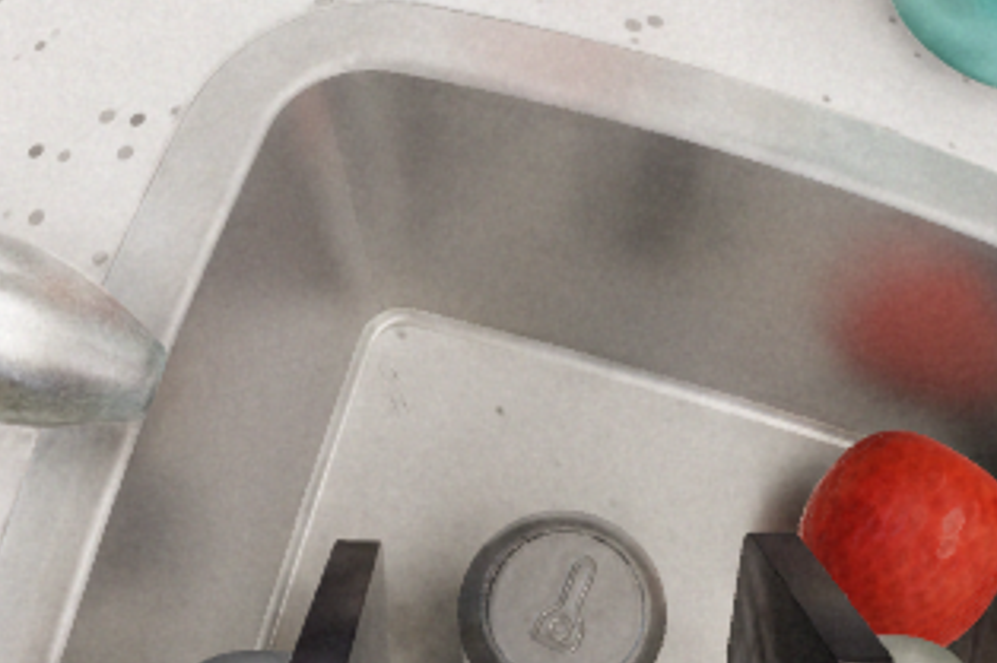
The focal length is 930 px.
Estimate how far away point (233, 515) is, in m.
0.148
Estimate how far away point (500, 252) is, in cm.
16.4
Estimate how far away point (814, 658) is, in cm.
9.7
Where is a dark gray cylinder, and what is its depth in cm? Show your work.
Location: (573, 617)
Edge pixels: (458, 615), (666, 615)
Size in pixels = 666 − 458 = 208 px
Physical size ≈ 2.8 cm
Depth = focal length × physical size / size in pixels = 930 × 2.8 / 208 = 12.5 cm
